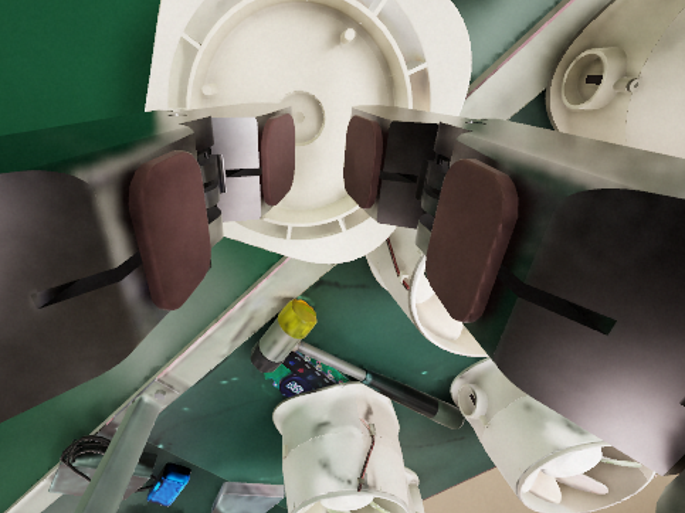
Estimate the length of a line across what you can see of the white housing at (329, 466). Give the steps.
True size ≈ 12.2 cm
Edge pixels: (283, 474), (402, 455)
Size in the image = √((402 − 283)² + (474 − 455)²) = 121 px
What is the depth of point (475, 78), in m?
0.237
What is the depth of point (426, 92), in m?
0.159
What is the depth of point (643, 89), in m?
0.181
